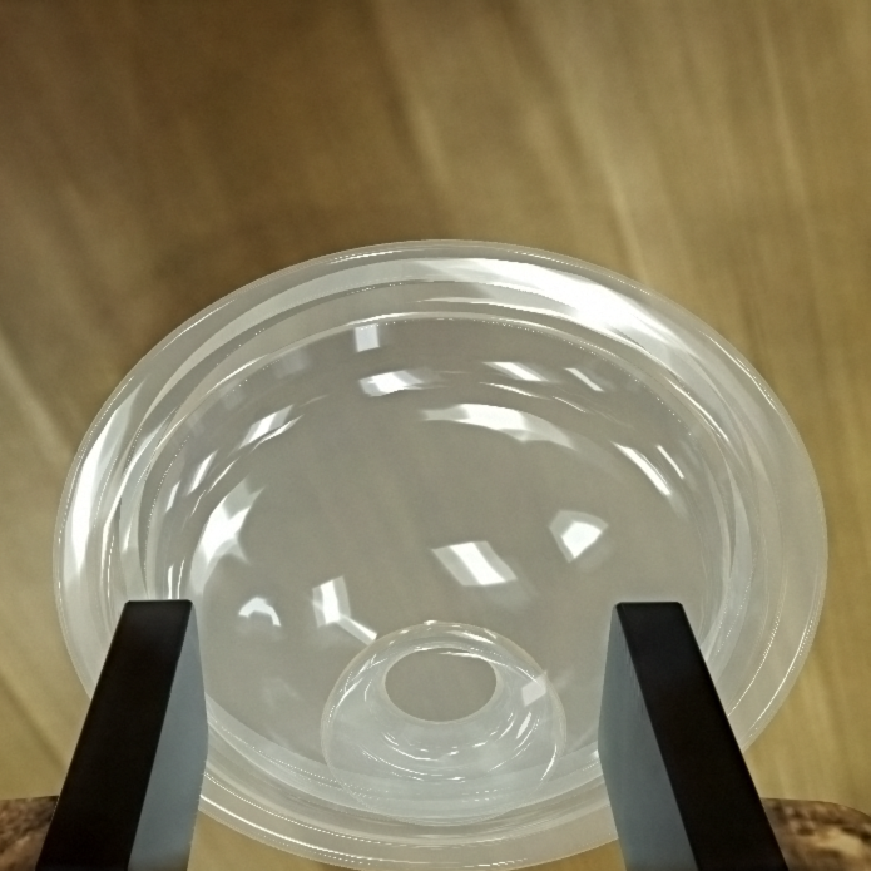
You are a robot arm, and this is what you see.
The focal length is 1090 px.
end effector tip to the spot at 1,365 distance ... 5.9 centimetres
end effector tip to the spot at 811,113 distance ... 7.3 centimetres
end effector tip to the spot at 832,45 distance ... 7.8 centimetres
